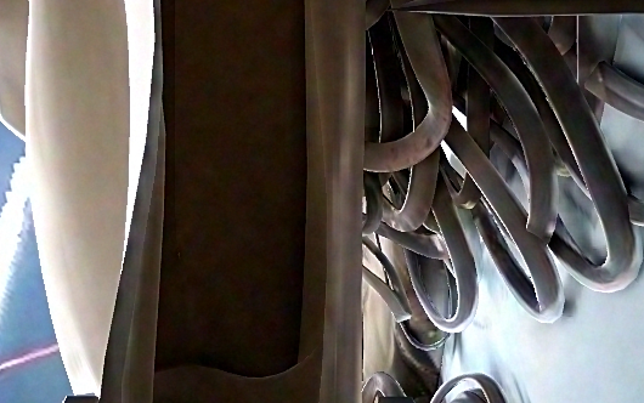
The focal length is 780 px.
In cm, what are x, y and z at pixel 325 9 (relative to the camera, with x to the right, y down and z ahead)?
(0.0, -3.7, 15.1)

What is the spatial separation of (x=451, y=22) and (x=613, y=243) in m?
0.17

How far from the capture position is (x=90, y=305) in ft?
0.83

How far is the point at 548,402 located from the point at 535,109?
0.696 ft

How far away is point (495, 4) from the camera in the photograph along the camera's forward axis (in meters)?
0.11

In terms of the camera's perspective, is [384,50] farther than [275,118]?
Yes

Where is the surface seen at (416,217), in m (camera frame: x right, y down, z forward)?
(0.065, 0.011, 0.566)

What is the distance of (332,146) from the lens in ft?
0.47

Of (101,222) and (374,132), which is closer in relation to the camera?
(101,222)

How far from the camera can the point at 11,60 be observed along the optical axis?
2.188ft

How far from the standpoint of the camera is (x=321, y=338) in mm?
288

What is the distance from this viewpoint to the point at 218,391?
0.951 feet

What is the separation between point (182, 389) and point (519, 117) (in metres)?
0.29

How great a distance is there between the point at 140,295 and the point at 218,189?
0.586 feet

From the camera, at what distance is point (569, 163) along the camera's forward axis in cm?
48.7

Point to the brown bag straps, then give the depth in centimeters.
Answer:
(572, 136), 41.7 centimeters

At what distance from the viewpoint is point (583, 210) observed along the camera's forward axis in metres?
0.51

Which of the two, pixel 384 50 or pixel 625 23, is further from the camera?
pixel 384 50
